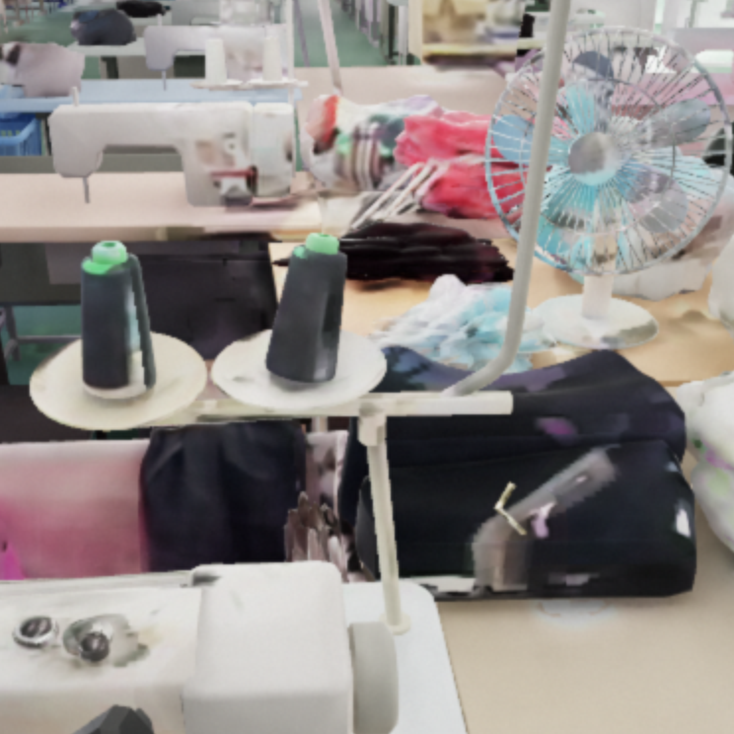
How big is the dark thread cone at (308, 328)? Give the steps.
Real size ≈ 12.0 cm
Opposite edges: (297, 380), (329, 234)
Size in pixels = sqrt((329 - 297)^2 + (380 - 234)^2) = 149 px
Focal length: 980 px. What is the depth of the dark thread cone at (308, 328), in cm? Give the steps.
Depth = focal length * real size / size in pixels = 980 * 12.0 / 149 = 78.9 cm
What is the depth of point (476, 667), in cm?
96.5
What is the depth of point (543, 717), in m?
0.907
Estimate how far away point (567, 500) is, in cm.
104.0
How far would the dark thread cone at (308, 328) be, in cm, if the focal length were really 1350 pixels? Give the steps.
Depth = focal length * real size / size in pixels = 1350 * 12.0 / 149 = 108.7 cm
